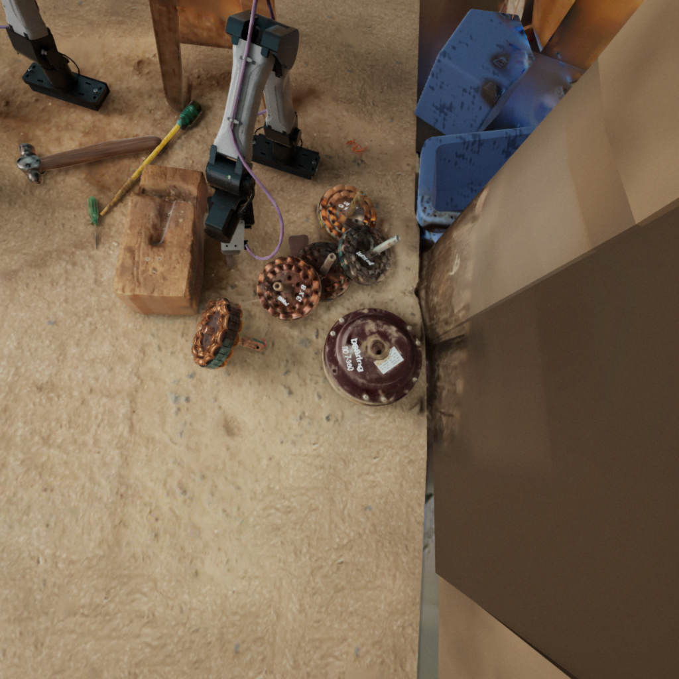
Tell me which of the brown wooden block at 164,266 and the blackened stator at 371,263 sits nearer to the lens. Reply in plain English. The brown wooden block at 164,266 and the blackened stator at 371,263 differ in depth, and the closer of them is the brown wooden block.
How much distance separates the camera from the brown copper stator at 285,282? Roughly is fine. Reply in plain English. The photo places the brown copper stator at 285,282 at a depth of 94 cm.
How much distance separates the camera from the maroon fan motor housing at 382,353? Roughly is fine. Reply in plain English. Seen from the camera, the maroon fan motor housing at 382,353 lies at a depth of 88 cm.
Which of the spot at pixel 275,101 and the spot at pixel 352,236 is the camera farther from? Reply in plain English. Looking at the spot at pixel 275,101 and the spot at pixel 352,236, the one further back is the spot at pixel 352,236.
